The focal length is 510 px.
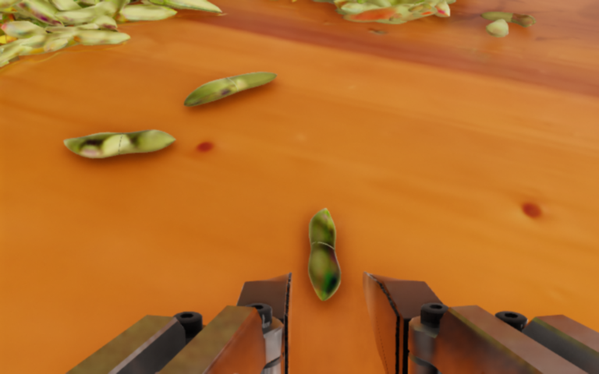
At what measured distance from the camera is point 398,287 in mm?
125

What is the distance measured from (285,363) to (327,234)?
7.7 centimetres

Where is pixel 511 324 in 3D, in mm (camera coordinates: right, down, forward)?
(38, 24, 91)

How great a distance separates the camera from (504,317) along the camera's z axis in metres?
0.092

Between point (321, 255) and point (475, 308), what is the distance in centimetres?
9.1

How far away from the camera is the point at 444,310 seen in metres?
0.096

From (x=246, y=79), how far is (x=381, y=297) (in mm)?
169

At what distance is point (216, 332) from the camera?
0.076 metres

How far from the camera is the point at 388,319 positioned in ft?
0.387

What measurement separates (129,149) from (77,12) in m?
0.142

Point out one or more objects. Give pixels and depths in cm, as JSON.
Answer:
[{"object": "green edamame pod", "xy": [327, 233], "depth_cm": 18.3}]

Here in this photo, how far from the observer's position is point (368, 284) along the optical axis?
15.1cm

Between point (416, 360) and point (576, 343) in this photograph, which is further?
point (416, 360)

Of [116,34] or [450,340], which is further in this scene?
[116,34]

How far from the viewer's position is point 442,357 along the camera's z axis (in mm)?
89

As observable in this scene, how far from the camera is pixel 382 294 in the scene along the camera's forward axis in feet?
0.412

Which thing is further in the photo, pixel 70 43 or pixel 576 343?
pixel 70 43

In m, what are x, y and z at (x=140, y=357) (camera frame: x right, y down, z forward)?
(-0.022, 0.024, 0.071)
